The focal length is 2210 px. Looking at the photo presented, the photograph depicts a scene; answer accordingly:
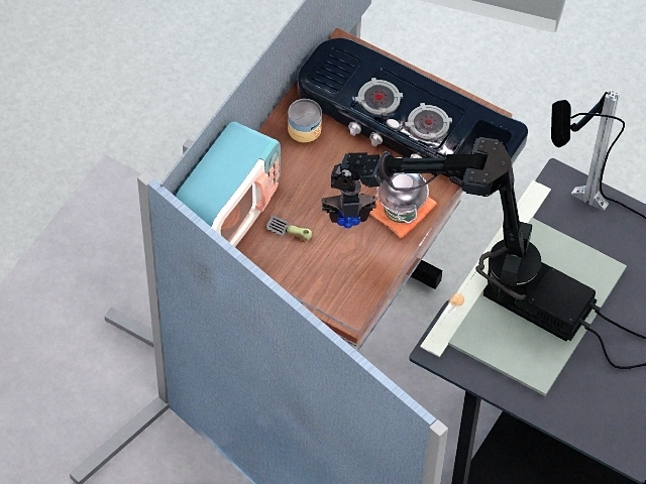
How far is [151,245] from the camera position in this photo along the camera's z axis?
13.700 ft

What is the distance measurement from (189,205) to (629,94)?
1537mm

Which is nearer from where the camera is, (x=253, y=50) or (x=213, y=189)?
(x=213, y=189)

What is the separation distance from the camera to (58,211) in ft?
16.400

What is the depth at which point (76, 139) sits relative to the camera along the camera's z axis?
510.3 centimetres

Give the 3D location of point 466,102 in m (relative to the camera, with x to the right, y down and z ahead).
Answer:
(0.278, -0.271, 4.288)

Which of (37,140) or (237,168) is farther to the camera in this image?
(37,140)

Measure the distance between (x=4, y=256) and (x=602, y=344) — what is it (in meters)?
1.521

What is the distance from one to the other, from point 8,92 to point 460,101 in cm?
133.6

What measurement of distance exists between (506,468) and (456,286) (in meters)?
0.565

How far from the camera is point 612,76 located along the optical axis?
5.224 meters

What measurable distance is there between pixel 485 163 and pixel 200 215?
1.813ft

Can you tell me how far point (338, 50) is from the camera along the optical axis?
4352 millimetres

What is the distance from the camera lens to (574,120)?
515.5 cm

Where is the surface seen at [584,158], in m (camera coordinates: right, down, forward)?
(0.603, -0.192, 5.098)

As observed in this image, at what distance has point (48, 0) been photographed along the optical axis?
5314 millimetres

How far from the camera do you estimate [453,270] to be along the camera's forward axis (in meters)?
4.934

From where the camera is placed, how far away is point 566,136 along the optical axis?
3.862 meters

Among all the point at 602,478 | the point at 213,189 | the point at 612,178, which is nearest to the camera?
the point at 213,189

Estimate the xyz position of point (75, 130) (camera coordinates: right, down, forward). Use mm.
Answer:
(-572, -258, 5116)

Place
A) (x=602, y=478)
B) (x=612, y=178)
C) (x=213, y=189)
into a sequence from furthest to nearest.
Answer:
(x=612, y=178) → (x=602, y=478) → (x=213, y=189)

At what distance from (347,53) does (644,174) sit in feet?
3.369

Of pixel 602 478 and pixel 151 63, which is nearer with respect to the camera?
pixel 602 478
